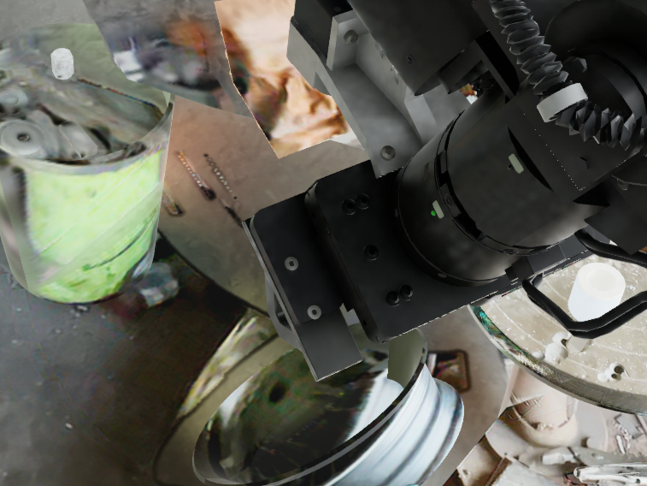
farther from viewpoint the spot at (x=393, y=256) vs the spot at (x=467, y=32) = the spot at (x=393, y=256)
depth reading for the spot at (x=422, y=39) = 452 mm
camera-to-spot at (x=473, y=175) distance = 467 mm
